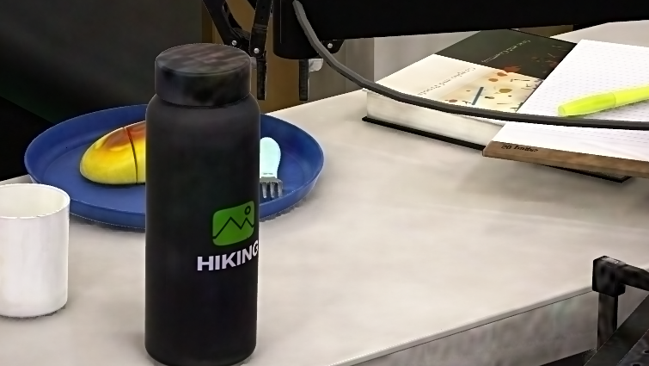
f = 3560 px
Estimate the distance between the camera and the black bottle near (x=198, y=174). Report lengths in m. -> About 2.51 meters.
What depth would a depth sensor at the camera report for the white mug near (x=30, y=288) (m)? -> About 2.65 meters.
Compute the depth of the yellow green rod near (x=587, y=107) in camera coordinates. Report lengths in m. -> About 2.97 meters.
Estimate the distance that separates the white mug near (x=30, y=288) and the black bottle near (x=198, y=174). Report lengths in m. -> About 0.21 meters.
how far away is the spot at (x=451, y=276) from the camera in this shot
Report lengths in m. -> About 2.74 meters.
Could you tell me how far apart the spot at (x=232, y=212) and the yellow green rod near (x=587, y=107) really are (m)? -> About 0.53 meters.
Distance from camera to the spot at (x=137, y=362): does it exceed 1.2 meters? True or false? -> True.
